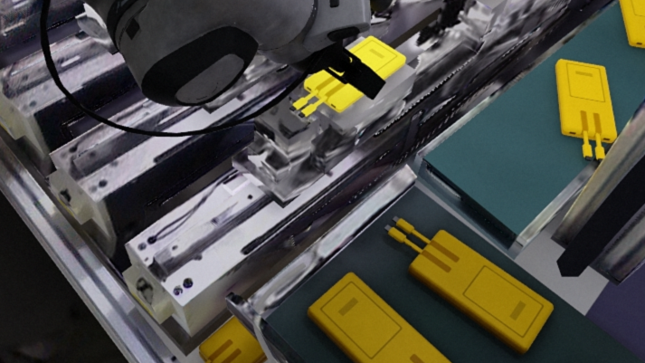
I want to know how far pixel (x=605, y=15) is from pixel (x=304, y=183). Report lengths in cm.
About 59.4 cm, straight-line.
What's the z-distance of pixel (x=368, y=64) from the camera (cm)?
I'd say 77.8 cm.
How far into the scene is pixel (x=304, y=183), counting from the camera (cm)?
About 74.4 cm from the camera.
